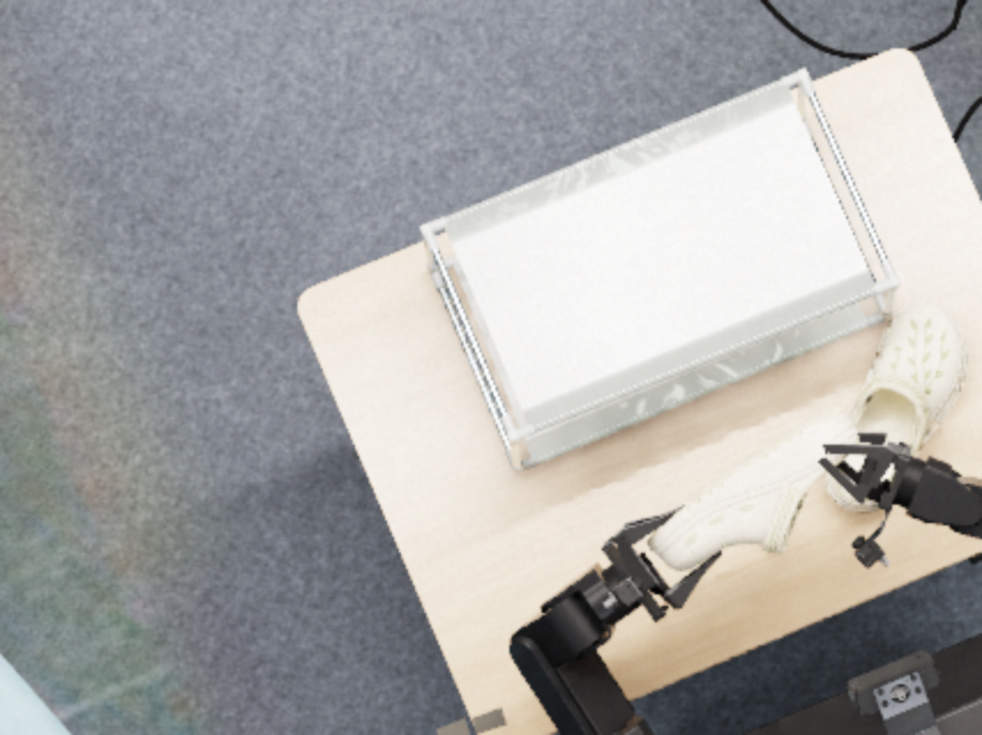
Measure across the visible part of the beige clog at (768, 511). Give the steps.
Real size ≈ 10.2 cm
Opposite edges: (737, 464), (788, 542)
Size in pixels = √((788 − 737)² + (542 − 464)²) = 93 px
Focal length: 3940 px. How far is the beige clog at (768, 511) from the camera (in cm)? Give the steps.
Distance from the camera = focal length × real size / size in pixels = 3940 × 10.2 / 93 = 432.1 cm
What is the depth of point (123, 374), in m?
5.255
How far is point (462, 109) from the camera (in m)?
5.317
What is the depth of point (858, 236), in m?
4.683
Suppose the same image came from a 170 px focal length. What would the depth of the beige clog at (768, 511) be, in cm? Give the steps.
Distance from the camera = focal length × real size / size in pixels = 170 × 10.2 / 93 = 18.6 cm
